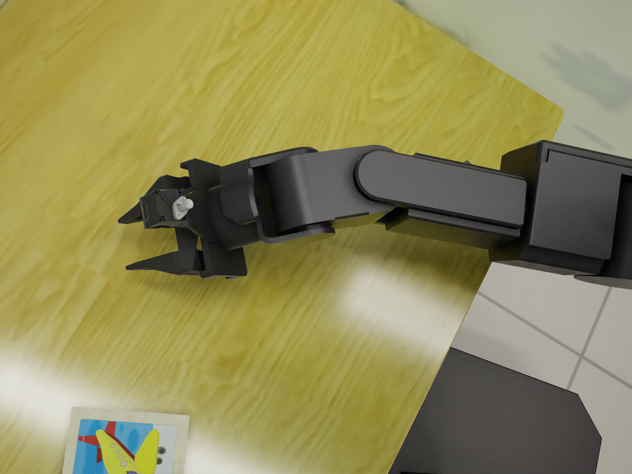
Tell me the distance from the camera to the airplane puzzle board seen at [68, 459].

Roughly 700 mm.

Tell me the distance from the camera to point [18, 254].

Roughly 746 mm.

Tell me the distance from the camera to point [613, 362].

Roughly 1671 mm.

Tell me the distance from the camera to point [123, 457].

Roughly 711 mm.

